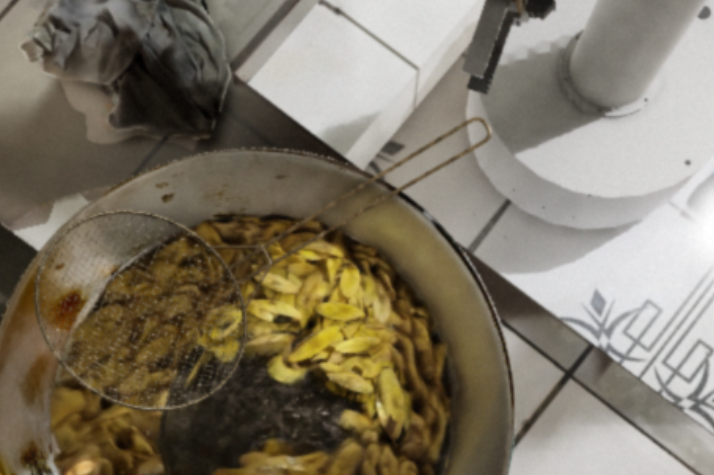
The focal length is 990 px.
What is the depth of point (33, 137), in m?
1.401
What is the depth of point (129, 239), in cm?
118.7
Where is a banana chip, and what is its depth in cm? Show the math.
Position in the image: (388, 381)
Opposite edges: (384, 365), (395, 440)
Apparent size = √((395 - 384)² + (440 - 365)²) = 76 px
Physical size ≈ 8.6 cm
Distance = focal length · physical size / apparent size = 990 · 8.6 / 76 = 112.0 cm
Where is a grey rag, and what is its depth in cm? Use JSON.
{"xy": [187, 79], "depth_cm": 137.2}
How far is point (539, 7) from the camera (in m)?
1.054
